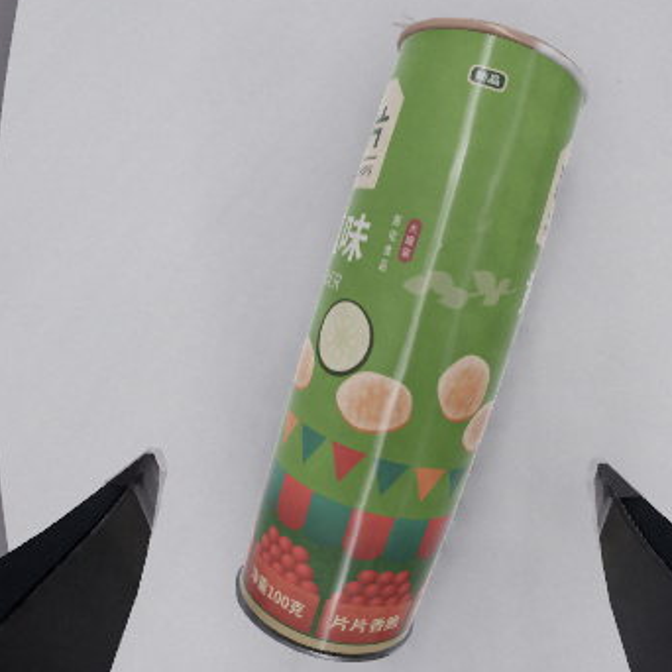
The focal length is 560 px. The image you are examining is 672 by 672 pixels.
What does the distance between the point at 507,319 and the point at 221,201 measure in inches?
5.30

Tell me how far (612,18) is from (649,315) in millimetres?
127

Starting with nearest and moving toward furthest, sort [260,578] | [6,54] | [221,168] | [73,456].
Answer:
1. [260,578]
2. [221,168]
3. [73,456]
4. [6,54]

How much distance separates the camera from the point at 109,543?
0.298 ft

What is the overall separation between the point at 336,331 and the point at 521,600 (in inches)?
5.86

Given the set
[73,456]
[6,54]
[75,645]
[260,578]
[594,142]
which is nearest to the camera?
[75,645]

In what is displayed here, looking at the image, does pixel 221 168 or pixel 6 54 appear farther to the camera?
pixel 6 54

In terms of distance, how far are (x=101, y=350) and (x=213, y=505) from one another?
0.09m

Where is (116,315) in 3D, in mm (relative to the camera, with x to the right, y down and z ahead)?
(-102, -8, 246)

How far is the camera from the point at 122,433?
25.0 centimetres

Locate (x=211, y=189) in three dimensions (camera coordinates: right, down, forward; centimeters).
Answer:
(-5.5, -6.2, 23.2)

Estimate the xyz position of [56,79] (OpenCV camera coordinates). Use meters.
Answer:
(-0.152, -0.130, 0.250)

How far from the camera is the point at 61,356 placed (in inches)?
10.07

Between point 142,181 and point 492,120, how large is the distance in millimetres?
165

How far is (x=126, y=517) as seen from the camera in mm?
97

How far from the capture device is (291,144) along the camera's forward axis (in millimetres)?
223

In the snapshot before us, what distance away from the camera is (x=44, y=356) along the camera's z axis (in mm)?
259

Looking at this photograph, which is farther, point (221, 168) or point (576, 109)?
point (221, 168)

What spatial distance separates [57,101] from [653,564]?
306mm

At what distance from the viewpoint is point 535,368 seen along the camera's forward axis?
0.678 ft

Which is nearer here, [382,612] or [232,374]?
[382,612]

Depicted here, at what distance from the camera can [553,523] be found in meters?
0.21

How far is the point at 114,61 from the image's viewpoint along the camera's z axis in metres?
0.24
